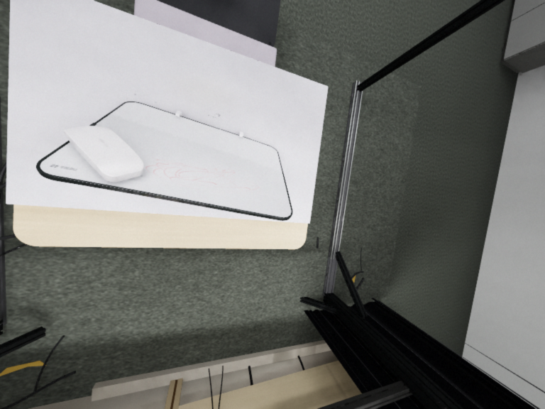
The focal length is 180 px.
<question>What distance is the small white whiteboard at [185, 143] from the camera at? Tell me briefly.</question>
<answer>Depth: 401 mm.</answer>
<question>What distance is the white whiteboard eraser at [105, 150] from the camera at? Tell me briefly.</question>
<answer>Depth: 267 mm.</answer>
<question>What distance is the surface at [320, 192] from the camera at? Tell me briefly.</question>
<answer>Depth: 1447 mm.</answer>
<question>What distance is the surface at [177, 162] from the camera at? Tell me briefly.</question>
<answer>Depth: 349 mm.</answer>
